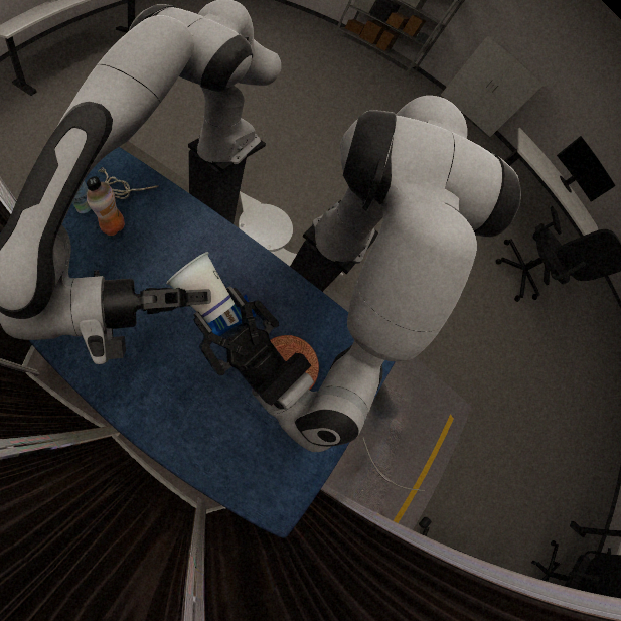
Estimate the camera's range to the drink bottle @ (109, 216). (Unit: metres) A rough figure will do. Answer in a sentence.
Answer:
The drink bottle @ (109, 216) appears at a camera distance of 0.62 m.
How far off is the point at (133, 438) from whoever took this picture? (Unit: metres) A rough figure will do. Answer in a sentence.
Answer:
Looking through the camera, the point at (133, 438) is about 0.57 m away.
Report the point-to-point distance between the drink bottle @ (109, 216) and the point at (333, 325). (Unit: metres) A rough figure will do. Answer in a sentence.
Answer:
The drink bottle @ (109, 216) and the point at (333, 325) are 0.65 m apart.
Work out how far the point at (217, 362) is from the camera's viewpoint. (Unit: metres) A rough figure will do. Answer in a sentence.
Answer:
Judging by eye, the point at (217, 362) is 0.46 m from the camera.
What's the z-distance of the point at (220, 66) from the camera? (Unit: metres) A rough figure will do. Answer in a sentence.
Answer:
The camera sees the point at (220, 66) at a depth of 0.33 m.
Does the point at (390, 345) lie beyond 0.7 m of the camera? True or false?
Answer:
False
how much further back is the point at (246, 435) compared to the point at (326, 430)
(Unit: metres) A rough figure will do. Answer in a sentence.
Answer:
Seen from the camera, the point at (246, 435) lies further off than the point at (326, 430) by about 0.21 m.
